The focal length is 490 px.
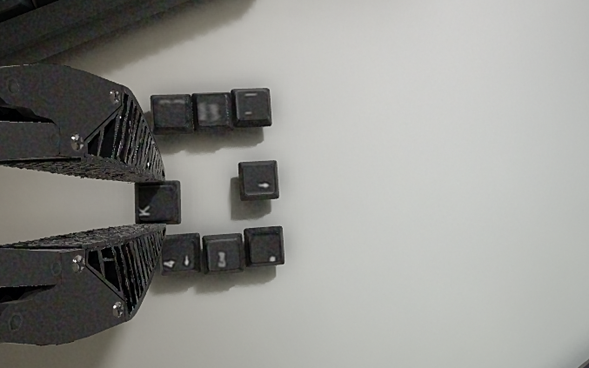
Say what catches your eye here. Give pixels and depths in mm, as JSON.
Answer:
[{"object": "black keycap", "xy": [214, 117], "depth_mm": 219}, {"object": "arrow keycap", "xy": [263, 175], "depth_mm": 221}]

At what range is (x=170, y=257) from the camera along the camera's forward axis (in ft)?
0.703

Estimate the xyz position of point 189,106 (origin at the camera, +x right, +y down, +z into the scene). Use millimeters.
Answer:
(-47, -34, 220)

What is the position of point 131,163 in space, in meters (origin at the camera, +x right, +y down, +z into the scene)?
(-0.052, -0.006, 0.160)

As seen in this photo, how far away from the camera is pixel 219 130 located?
22.3 cm

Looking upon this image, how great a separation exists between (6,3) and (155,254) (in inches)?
4.52

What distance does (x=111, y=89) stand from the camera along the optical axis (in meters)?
0.149

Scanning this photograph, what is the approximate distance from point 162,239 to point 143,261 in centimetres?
2.4

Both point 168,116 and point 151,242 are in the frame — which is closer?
point 151,242

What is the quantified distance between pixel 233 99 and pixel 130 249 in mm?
91

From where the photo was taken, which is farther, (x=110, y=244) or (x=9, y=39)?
(x=9, y=39)

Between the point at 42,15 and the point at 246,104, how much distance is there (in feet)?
0.288

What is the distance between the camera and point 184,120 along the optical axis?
21.7 centimetres

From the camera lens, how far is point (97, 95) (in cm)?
14.2

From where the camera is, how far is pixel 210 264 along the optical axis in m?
0.216

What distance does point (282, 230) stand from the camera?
0.738 ft

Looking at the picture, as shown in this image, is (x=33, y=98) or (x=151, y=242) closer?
(x=33, y=98)

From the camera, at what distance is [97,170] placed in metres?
0.156
